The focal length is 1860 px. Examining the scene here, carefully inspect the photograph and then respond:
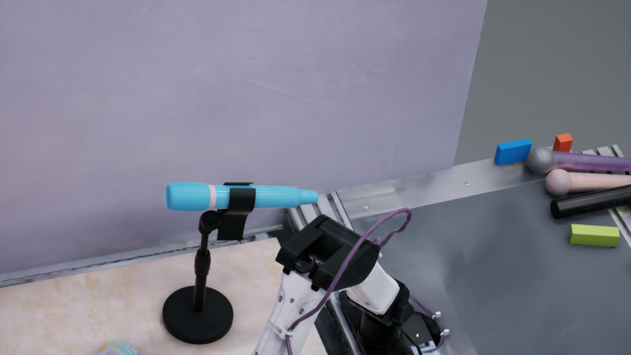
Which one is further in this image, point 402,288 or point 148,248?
point 148,248

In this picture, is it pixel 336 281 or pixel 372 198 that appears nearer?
pixel 336 281

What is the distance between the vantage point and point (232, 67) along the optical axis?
2.850 meters

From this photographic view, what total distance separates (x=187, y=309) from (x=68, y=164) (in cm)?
29.1

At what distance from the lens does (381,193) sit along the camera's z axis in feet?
10.301

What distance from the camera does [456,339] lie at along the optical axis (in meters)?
2.930

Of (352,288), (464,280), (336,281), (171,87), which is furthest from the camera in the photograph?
(464,280)

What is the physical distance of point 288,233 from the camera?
307.5 cm

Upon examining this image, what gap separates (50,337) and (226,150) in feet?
1.348

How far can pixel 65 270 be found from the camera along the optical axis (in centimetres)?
301.0

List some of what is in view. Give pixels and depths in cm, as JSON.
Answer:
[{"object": "purple rod", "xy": [543, 160], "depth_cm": 317.3}, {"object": "blue block", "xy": [512, 155], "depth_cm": 320.3}, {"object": "lime block", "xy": [610, 236], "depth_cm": 308.3}, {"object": "black stand", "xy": [197, 309], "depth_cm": 288.6}, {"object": "black cylindrical rod", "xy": [577, 203], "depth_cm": 311.9}]

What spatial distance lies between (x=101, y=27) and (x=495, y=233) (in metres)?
0.792

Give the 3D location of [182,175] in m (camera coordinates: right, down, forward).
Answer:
(-0.213, -0.003, 2.983)

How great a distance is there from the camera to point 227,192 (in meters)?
2.714

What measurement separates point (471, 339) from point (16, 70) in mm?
829

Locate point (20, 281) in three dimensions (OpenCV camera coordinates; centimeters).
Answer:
(-46.9, 16.5, 294.4)

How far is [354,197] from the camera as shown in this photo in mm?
3127

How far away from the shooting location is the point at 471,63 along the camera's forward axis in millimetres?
3028
